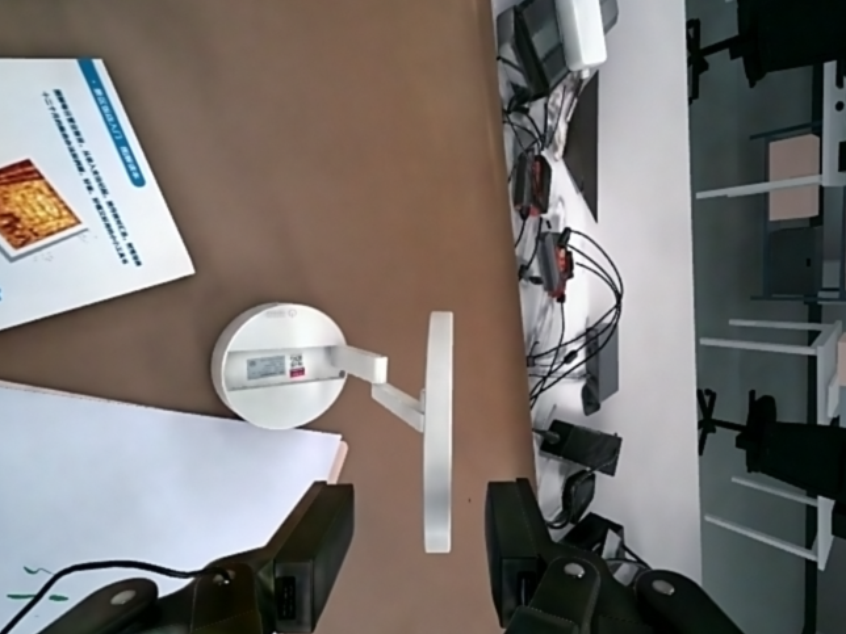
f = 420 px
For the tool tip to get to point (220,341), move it 199mm to the left, 37mm up and 221mm forward.
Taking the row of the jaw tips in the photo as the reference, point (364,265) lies above it.
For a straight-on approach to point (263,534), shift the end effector 177mm to the left and 156mm down.
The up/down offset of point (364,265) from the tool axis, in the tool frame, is 112mm up.
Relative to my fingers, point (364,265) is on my left.
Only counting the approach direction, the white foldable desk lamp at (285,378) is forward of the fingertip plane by 245mm.
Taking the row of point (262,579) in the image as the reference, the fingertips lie above it.
